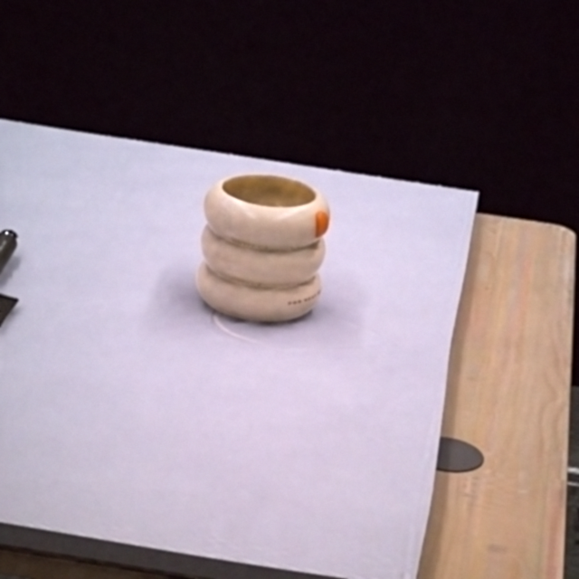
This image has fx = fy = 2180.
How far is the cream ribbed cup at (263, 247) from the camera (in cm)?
176.8
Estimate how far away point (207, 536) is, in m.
1.432
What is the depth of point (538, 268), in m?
2.020
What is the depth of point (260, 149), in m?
2.956
